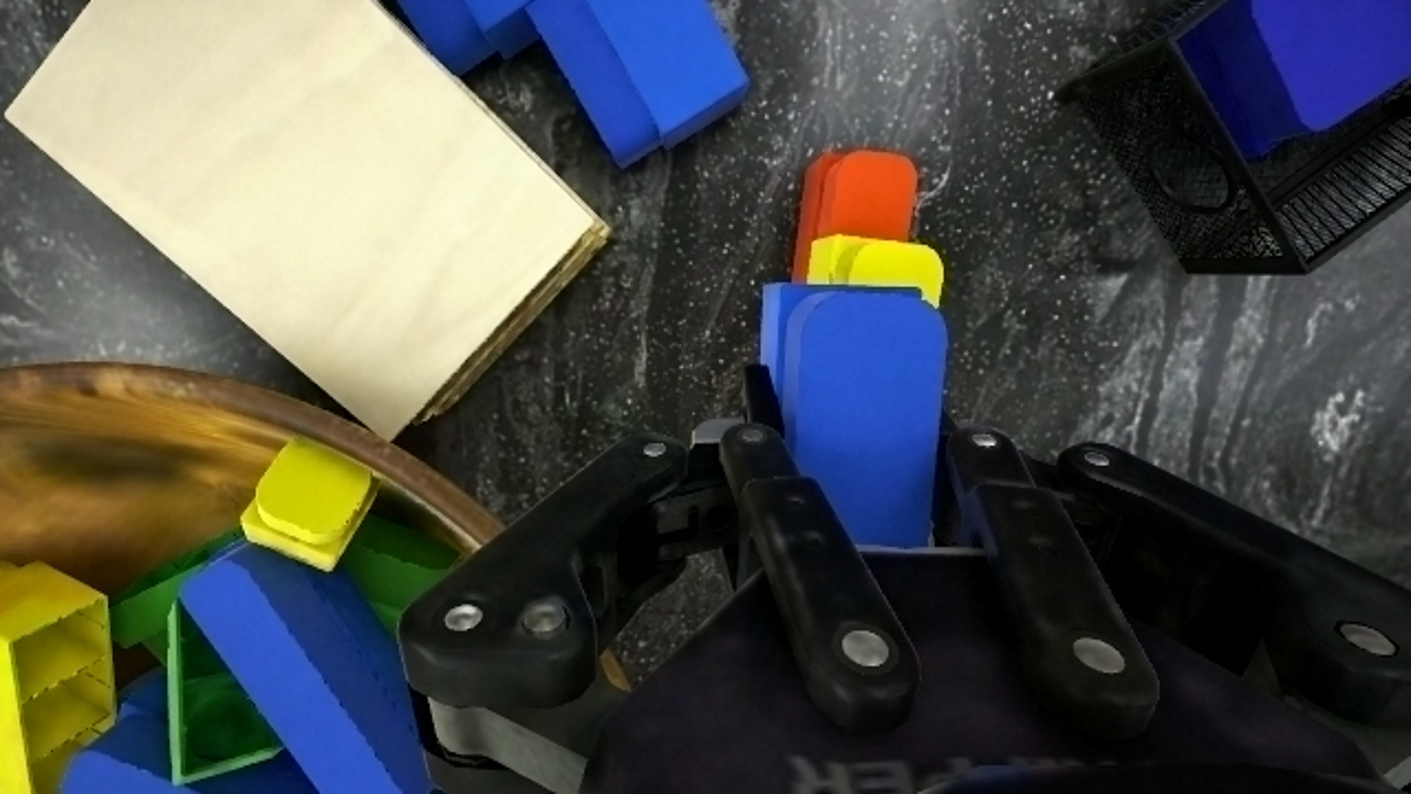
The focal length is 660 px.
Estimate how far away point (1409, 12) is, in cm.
23.5
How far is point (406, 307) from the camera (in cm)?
22.9
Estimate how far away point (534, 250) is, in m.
0.226
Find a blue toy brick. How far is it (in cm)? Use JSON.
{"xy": [629, 51], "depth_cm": 24.1}
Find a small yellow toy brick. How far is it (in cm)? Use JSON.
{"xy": [303, 481], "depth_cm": 20.8}
